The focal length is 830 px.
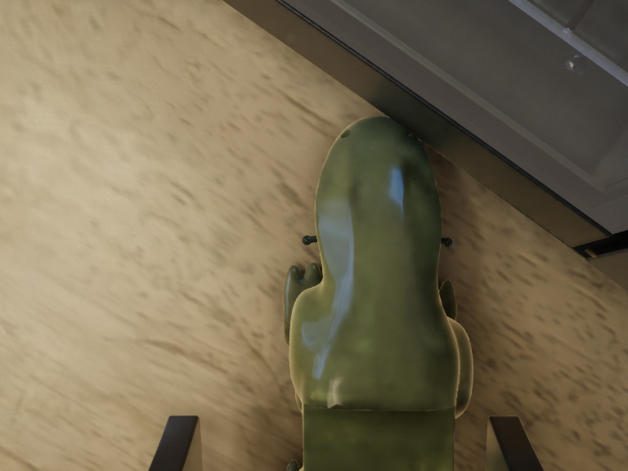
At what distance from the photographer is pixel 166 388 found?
0.23m

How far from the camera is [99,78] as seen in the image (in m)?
0.23

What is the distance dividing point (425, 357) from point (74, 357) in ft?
0.35

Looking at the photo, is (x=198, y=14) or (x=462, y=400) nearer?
(x=462, y=400)

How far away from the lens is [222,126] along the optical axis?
9.06 inches

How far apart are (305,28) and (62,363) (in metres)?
0.12

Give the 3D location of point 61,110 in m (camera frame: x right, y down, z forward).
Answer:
(-0.069, -0.034, 0.231)

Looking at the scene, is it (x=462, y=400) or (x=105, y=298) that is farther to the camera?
(x=105, y=298)

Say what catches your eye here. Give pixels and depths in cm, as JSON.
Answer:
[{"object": "green toy animal", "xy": [378, 352], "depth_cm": 17.4}]

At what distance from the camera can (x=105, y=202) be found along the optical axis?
23.1 cm

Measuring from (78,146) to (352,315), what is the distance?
0.327ft

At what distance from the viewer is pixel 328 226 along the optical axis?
0.618 ft

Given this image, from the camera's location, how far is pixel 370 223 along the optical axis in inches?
7.19

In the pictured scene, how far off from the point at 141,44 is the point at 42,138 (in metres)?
0.04

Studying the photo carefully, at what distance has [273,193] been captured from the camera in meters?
0.23

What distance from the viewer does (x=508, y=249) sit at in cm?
22.8

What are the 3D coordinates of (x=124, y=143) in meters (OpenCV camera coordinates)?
(-0.052, -0.025, 0.231)
